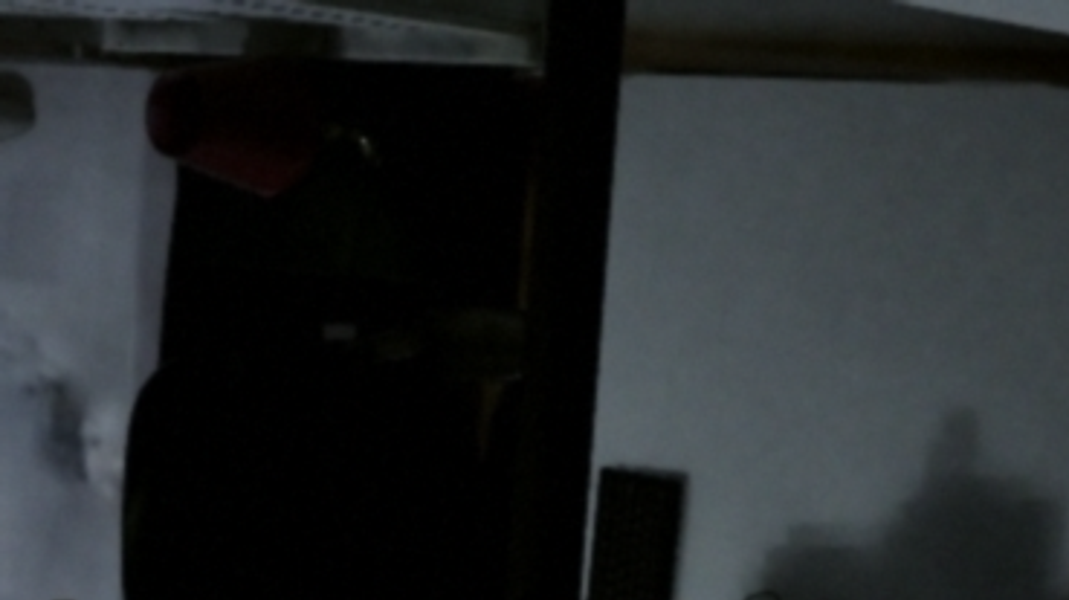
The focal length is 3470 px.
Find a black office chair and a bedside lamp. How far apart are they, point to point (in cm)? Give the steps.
Black office chair: pixel (247, 543), depth ~ 474.7 cm
Bedside lamp: pixel (233, 108), depth ~ 458.9 cm
Difference in the image plane ~ 57.4 cm
Depth difference = 474.7 - 458.9 = 15.8 cm
Straight-line distance = sqrt(difference in the image plane**2 + depth difference**2) = sqrt(57.4**2 + 15.8**2) = 59.5 cm
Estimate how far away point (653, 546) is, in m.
4.466
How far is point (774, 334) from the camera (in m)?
4.358
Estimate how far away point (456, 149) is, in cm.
488.2
